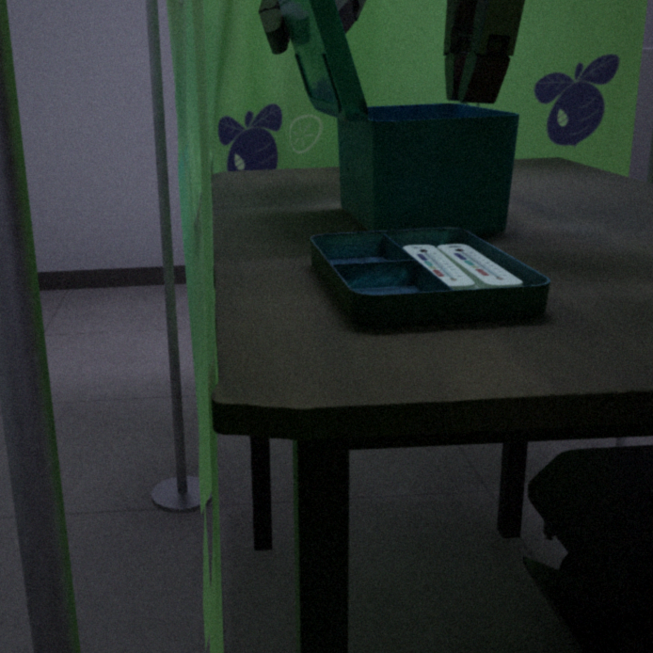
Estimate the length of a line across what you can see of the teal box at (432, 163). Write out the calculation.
Real size ≈ 32.2 cm
Opposite edges: (296, 63), (507, 219)
Apparent size = √((507 - 296)² + (219 - 63)²) = 262 px
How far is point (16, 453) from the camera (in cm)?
34.6
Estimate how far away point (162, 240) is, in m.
1.614
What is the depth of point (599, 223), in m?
0.925
